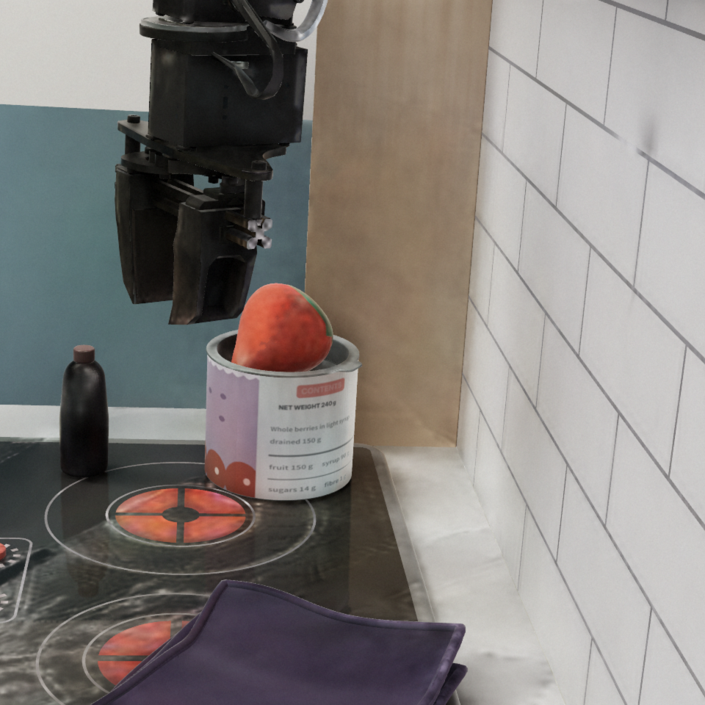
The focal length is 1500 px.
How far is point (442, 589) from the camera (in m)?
0.56
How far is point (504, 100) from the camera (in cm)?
60.4
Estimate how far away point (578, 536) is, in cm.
47.5
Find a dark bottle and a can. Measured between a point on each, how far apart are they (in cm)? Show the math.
Dark bottle: pixel (81, 443), depth ≈ 62.1 cm
Can: pixel (311, 447), depth ≈ 61.0 cm
Gap in the image plane ≈ 9.5 cm
Depth gap = 62.1 - 61.0 = 1.1 cm
Total distance = √(gap in the image plane² + depth gap²) = √(9.5² + 1.1²) = 9.6 cm
